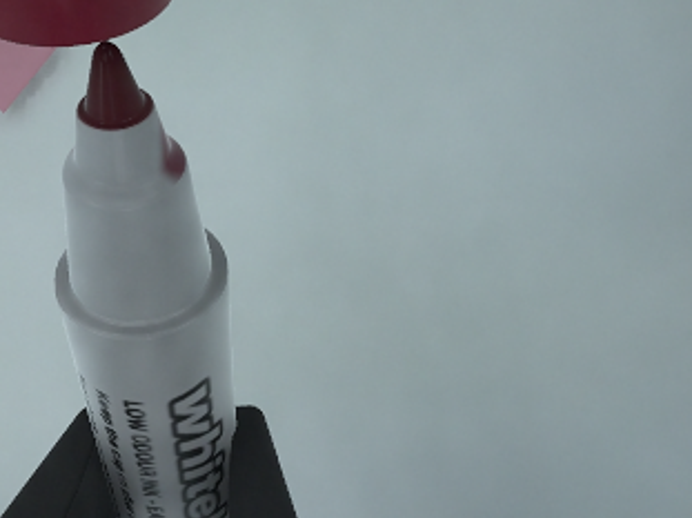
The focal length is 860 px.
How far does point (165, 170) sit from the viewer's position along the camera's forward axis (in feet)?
0.22

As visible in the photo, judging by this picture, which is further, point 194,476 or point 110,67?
point 194,476

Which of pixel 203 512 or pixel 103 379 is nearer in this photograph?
pixel 103 379

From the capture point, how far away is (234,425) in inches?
3.84

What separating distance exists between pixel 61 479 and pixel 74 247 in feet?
0.10

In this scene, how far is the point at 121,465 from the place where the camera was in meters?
0.09

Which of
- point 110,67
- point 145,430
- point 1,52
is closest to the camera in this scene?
point 110,67

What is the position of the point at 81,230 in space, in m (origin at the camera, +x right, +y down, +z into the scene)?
(-0.022, -0.002, 0.069)

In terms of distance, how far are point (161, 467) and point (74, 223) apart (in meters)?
0.03

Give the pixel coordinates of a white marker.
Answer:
(145, 243)

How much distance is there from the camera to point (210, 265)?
7.9cm

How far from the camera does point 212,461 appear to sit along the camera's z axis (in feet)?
0.31

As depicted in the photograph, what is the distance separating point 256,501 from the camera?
86 millimetres

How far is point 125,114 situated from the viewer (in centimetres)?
6.4

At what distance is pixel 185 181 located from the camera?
0.07 meters

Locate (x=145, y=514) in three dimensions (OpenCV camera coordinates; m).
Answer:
(-0.023, 0.030, 0.098)
